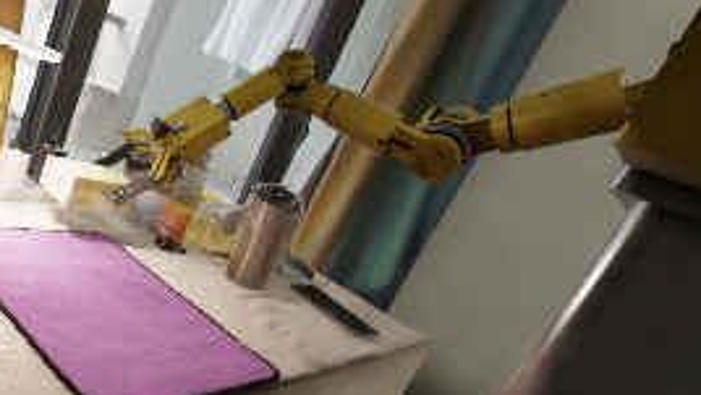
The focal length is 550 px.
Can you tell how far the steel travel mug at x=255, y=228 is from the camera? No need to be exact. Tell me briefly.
87 cm from the camera.
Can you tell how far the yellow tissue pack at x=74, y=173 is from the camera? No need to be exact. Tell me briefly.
72 cm from the camera.
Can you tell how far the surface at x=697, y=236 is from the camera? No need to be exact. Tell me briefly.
38 cm from the camera.
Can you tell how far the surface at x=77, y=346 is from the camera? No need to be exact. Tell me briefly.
48 cm from the camera.
